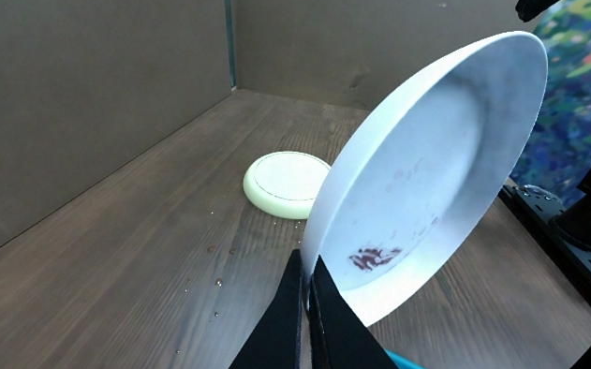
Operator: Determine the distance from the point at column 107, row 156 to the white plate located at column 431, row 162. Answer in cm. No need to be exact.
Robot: 46 cm
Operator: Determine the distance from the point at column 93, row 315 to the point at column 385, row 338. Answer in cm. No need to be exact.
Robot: 30 cm
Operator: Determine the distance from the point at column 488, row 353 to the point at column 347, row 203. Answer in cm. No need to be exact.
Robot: 27 cm
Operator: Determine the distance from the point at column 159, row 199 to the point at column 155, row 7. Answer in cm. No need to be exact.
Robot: 36 cm
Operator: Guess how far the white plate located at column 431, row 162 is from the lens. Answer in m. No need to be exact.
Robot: 0.13 m
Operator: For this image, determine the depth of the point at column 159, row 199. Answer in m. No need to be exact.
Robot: 0.34 m
